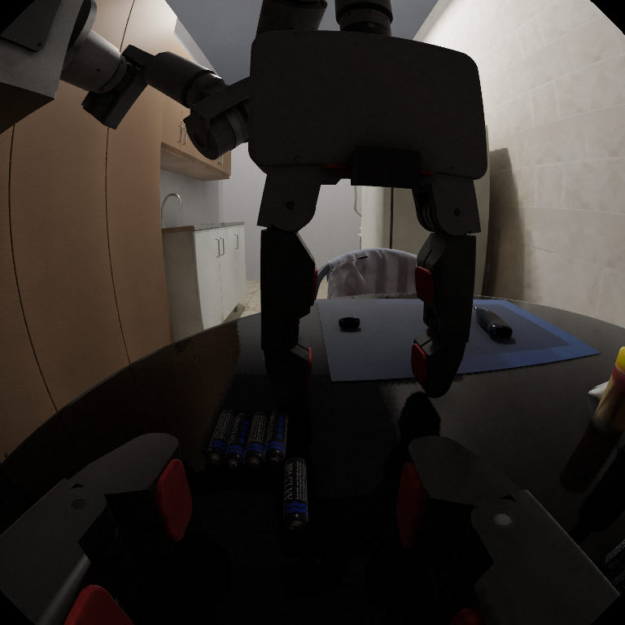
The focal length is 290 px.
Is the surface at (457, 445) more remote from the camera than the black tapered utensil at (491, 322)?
No
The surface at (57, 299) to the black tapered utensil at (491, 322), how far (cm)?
Approx. 109.0 cm
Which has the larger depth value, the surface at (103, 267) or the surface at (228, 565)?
The surface at (103, 267)
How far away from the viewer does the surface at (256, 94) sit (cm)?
Approx. 15.4 cm
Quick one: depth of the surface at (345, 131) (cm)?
Approx. 16.4 cm
